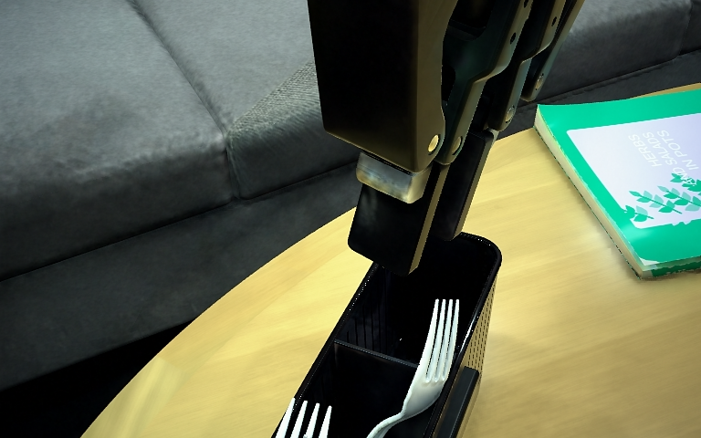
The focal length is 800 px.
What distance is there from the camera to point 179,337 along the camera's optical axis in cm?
52.2

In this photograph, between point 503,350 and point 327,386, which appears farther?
point 503,350

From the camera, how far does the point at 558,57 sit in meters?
1.04

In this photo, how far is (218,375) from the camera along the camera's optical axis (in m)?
0.50

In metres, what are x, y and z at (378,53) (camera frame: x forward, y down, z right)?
(0.163, -0.034, 0.006)

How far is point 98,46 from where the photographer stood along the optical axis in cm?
101.1

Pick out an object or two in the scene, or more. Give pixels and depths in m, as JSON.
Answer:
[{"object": "white fork", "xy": [415, 396], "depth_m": 0.345}]

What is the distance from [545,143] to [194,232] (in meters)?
0.45

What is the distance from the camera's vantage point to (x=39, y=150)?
860 millimetres

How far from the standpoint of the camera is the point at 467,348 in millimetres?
375

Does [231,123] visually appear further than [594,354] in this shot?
Yes

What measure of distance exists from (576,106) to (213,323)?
0.37 m

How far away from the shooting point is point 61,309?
0.92m

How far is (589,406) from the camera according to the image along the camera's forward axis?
0.48m

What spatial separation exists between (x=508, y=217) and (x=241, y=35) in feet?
1.75

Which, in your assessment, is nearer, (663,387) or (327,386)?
(327,386)

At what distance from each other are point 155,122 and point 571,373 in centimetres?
57.2

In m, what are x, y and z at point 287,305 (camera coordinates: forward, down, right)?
(0.542, 0.058, -0.043)
